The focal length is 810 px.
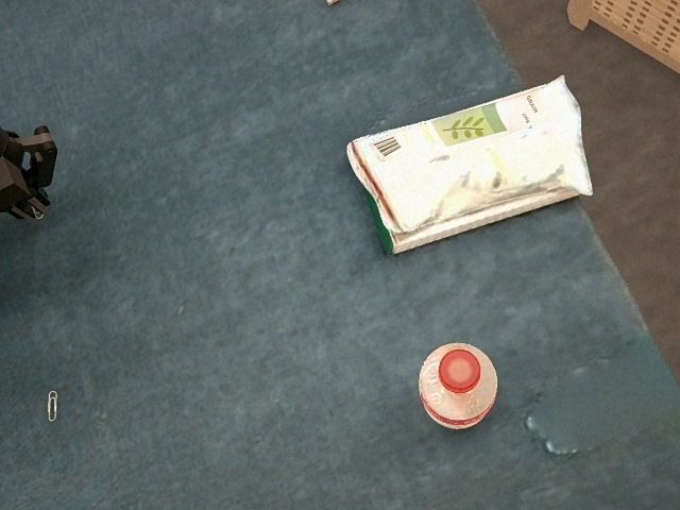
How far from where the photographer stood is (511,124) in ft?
2.459

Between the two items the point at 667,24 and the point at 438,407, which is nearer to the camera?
the point at 438,407

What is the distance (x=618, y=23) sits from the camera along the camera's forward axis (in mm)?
1550

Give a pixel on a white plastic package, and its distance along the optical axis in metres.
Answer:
[407,194], 0.749 metres

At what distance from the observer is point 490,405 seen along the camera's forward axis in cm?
63.2

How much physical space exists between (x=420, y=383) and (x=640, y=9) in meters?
1.108

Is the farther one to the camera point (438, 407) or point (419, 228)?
point (419, 228)

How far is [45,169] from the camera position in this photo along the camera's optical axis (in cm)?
71.3

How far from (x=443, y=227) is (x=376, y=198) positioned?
0.068 m

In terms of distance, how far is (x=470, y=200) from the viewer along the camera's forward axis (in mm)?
744

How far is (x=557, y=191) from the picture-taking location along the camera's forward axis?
747mm

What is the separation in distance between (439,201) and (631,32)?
0.998m

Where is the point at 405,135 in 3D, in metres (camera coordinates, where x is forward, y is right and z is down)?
(0.767, 0.062, -0.113)

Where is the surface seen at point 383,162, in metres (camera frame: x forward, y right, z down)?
(0.762, 0.041, -0.088)

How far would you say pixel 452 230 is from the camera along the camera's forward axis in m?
0.754

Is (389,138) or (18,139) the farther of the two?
(389,138)

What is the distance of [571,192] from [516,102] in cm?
9.8

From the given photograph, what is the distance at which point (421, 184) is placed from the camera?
2.455ft
